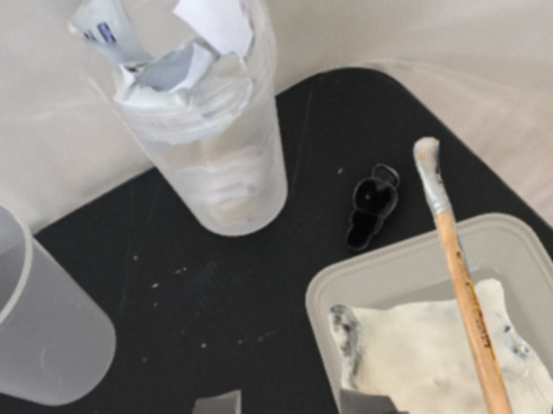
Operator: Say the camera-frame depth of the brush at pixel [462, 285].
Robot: about 28.7 cm
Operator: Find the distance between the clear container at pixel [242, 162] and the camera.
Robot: about 31.2 cm
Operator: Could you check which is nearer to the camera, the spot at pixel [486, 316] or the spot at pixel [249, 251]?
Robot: the spot at pixel [486, 316]
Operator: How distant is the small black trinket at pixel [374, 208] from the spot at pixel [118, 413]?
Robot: about 18.2 cm
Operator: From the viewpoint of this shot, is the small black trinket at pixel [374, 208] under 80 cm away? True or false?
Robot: true
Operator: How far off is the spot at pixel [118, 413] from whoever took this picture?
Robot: about 33.5 cm
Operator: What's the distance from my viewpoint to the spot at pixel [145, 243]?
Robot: about 39.0 cm
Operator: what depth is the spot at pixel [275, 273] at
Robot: about 36.1 cm
